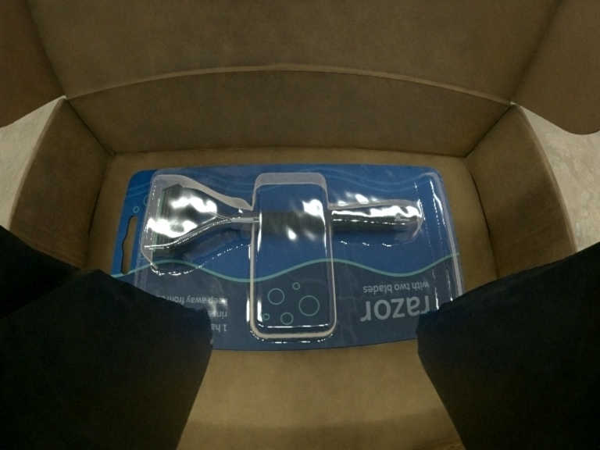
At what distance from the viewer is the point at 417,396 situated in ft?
0.39

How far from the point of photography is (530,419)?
0.03 metres

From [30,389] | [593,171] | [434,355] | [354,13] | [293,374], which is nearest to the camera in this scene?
[30,389]

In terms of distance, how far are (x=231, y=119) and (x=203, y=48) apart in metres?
0.05

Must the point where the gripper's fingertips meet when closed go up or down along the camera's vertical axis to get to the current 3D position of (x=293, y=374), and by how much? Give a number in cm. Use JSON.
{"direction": "down", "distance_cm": 5.1}

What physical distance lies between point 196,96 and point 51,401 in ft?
0.46

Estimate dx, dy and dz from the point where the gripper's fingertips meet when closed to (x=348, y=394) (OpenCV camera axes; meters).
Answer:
(0.019, 0.062, 0.044)

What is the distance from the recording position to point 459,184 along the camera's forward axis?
16.9cm

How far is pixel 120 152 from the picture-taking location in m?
0.16

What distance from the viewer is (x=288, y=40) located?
0.10 m

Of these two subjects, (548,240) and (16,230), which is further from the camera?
(548,240)

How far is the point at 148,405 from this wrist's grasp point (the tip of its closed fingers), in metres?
0.05

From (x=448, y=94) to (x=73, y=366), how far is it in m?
0.17

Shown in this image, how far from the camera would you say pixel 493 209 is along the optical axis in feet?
0.49

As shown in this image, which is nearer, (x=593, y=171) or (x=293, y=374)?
(x=293, y=374)

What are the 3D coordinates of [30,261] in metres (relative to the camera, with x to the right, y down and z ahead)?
(-0.029, 0.004, 0.020)

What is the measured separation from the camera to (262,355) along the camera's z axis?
0.411ft

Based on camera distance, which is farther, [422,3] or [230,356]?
[230,356]

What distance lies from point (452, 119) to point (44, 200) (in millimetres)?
229

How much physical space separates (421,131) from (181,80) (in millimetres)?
137

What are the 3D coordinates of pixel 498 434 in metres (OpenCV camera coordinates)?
(0.037, 0.039, 0.033)

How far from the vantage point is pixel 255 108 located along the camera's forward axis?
0.14 meters

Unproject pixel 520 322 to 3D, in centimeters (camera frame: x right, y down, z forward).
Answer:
(3.7, 1.6, 3.5)

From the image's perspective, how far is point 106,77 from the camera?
4.10 inches

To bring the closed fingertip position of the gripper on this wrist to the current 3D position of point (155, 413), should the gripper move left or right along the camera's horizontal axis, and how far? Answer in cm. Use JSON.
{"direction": "left", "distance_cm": 3.2}

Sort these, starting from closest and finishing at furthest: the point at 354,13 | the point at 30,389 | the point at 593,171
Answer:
1. the point at 30,389
2. the point at 354,13
3. the point at 593,171

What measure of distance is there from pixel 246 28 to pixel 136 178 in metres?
0.11
